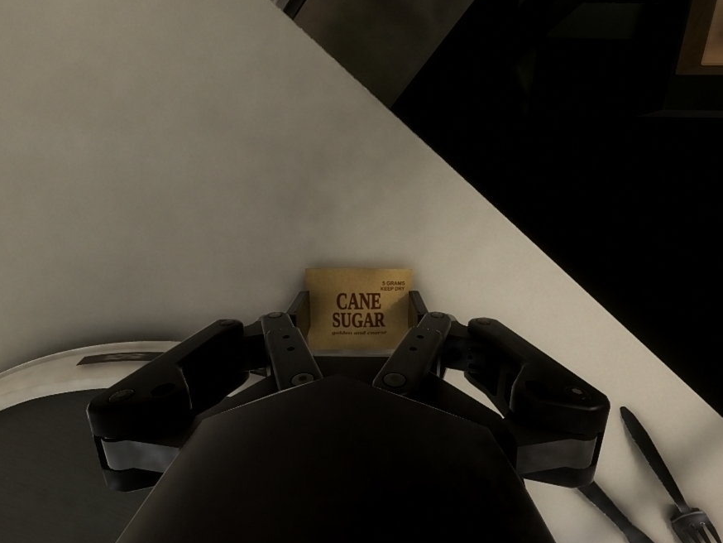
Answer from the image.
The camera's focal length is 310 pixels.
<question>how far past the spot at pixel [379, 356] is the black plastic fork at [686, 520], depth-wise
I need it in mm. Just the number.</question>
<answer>108</answer>
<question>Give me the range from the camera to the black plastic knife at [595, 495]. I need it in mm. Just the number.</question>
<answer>211</answer>
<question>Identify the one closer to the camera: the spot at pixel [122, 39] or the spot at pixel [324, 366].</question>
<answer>spot at pixel [324, 366]</answer>
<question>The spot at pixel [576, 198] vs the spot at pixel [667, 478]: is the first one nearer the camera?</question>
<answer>no</answer>
